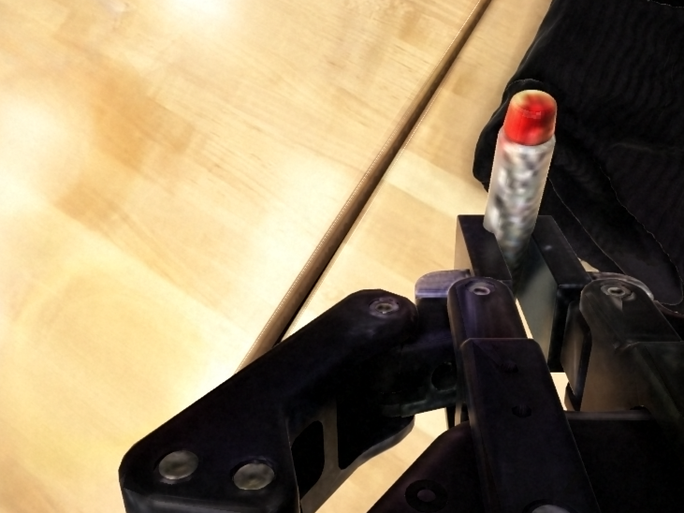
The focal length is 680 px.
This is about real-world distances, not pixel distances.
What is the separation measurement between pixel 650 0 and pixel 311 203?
0.249 metres

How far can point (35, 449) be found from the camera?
0.465 meters

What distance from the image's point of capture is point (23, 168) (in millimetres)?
510

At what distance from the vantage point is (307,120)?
48.9 cm

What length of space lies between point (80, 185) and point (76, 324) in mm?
103

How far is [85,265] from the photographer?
48.8cm

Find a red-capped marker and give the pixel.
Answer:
(516, 183)

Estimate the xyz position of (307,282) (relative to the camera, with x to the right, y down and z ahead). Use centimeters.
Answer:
(-2.5, 1.8, 48.1)

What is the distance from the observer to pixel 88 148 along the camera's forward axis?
507mm

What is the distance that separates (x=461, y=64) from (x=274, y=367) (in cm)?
42.1

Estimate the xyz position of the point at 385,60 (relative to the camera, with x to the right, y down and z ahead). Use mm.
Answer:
(32, -142, 491)

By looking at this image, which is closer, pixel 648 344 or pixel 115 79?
pixel 648 344

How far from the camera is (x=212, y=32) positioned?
0.513m

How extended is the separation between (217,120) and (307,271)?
133 millimetres

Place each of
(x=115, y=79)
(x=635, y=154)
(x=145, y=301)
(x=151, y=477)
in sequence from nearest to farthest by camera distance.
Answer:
(x=151, y=477) < (x=635, y=154) < (x=145, y=301) < (x=115, y=79)

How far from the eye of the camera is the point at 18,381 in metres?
0.477

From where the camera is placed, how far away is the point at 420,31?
492 mm

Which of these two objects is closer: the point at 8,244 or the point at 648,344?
the point at 648,344
